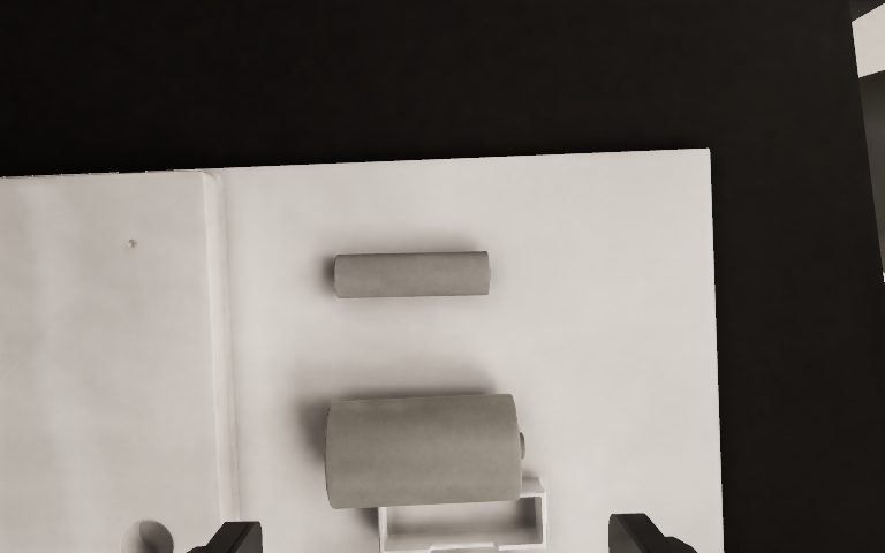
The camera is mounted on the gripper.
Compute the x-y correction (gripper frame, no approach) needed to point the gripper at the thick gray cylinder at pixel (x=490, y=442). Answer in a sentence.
The sideways and vertical offset from the gripper's axis to the thick gray cylinder at pixel (x=490, y=442) is 1.6 centimeters right and 1.1 centimeters up.
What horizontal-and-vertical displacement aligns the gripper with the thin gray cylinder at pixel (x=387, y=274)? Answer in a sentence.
To line the gripper up with the thin gray cylinder at pixel (x=387, y=274), it should move 1.5 centimeters left and 6.0 centimeters up.
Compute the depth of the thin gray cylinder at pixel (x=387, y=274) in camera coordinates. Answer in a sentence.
The thin gray cylinder at pixel (x=387, y=274) sits 20.6 centimeters from the camera.
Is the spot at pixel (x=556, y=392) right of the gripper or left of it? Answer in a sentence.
Relative to my fingers, the spot at pixel (x=556, y=392) is on my right.
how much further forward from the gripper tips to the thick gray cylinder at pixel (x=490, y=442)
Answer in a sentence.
The fingertips would draw level with the thick gray cylinder at pixel (x=490, y=442) after a forward move of 4.9 centimeters.
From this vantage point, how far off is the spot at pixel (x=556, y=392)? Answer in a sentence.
The spot at pixel (x=556, y=392) lies at roughly 22.2 centimeters from the camera.
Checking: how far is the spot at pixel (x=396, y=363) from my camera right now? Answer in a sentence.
From the viewpoint of this photo, the spot at pixel (x=396, y=363) is 22.1 centimeters away.
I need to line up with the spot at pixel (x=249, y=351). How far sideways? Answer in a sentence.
Laterally, the spot at pixel (x=249, y=351) lies away from the gripper tips by 6.3 centimeters left.
